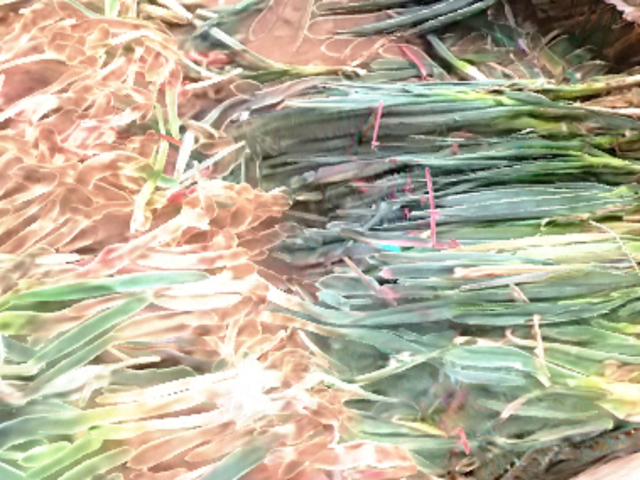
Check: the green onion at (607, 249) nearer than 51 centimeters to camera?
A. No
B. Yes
A

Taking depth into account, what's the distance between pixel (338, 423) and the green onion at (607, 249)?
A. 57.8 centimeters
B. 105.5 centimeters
A

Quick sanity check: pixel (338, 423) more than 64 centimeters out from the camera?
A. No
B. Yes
B

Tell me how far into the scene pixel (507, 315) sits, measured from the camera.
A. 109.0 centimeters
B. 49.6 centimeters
A

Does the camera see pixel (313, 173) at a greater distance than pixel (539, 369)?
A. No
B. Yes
B

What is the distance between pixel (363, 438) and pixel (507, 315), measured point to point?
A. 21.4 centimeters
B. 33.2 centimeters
B

